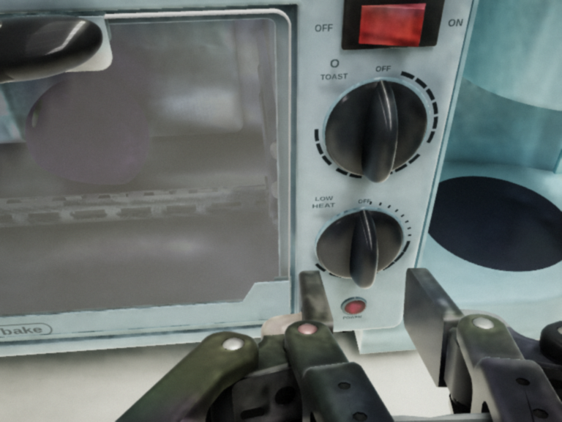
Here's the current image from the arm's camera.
Which is the closer of the two, the spot at pixel [524, 385] or the spot at pixel [355, 264]?

spot at pixel [524, 385]

Which is the closer of the two, the spot at pixel [353, 194] or the spot at pixel [431, 72]?

spot at pixel [431, 72]

Which is the closer of the two, the spot at pixel [557, 327] or the spot at pixel [72, 364]?

spot at pixel [557, 327]

Quick one: depth of the spot at pixel [36, 400]? Measure in cm. Number only.

25.6

Determine the distance from the spot at pixel [36, 400] to the spot at pixel [353, 194]. Measure in cm. Number only.

19.3

Give me the direct distance from the spot at pixel [557, 327] to the spot at pixel [431, 72]. Measure in cm. Number only.

8.8

From the spot at pixel [524, 385], how far is the spot at pixel [72, 364]? Measure in cm. Number only.

24.3

